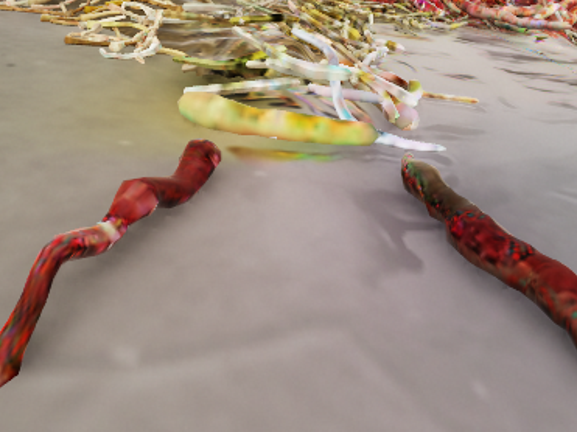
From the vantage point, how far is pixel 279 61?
21.2cm

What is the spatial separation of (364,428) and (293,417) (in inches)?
0.41

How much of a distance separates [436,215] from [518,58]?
0.256 m

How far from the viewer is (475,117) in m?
0.234

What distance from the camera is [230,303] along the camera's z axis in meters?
0.108

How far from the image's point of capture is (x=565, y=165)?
0.199 metres

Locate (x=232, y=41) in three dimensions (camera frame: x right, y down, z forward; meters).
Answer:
(-0.024, -0.076, 0.257)

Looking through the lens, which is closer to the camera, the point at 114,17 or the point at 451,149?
the point at 451,149

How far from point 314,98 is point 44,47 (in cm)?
10.6

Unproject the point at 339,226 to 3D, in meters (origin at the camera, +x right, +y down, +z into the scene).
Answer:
(0.012, 0.002, 0.137)

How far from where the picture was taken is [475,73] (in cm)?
30.4

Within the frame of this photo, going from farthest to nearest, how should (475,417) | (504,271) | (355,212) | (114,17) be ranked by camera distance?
(114,17) > (355,212) > (504,271) > (475,417)

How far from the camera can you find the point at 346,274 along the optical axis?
121 mm

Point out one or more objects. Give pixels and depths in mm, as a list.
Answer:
- dark red chili (120, 215): 115 mm

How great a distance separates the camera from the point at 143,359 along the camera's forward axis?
0.093 metres

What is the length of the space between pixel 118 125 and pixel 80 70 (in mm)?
52

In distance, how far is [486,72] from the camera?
0.312 m

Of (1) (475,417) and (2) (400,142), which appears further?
(2) (400,142)
